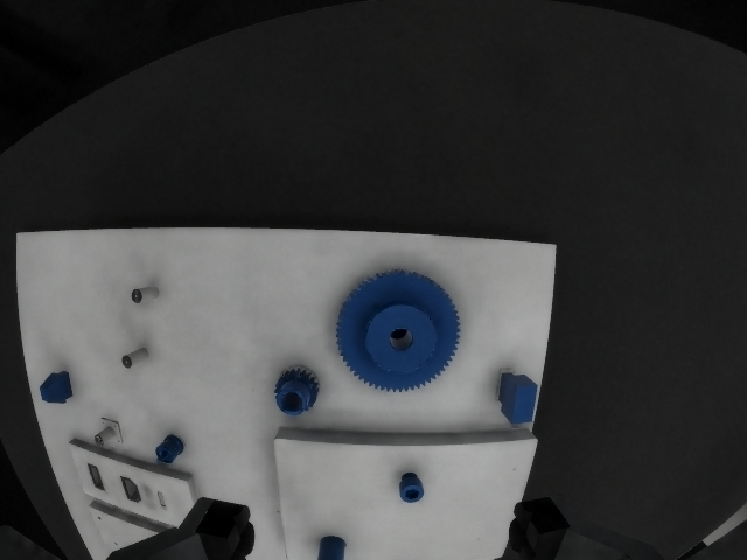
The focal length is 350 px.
**Question:** What would it take, sideways and vertically, for the arm to point at the small blue gear near (305, 385)? Reply in plain English.
**Answer:** Approximately 3.8 cm to the left and 1.1 cm up.

**Question:** How far left or right should I steer the arm to line up with the stepped blue cylinder near (162, 454)? Reply in plain English.
**Answer:** Just about 13.1 cm to the left.

**Question:** Camera view: the small blue screw near (412, 483) left or right of the gripper? Reply in plain English.
**Answer:** For the small blue screw near (412, 483), it's right.

**Question:** What advance is still needed to bring the fingertips level with the large blue gear near (405, 363)? Reply in plain English.
**Answer:** Around 8.0 cm forward.

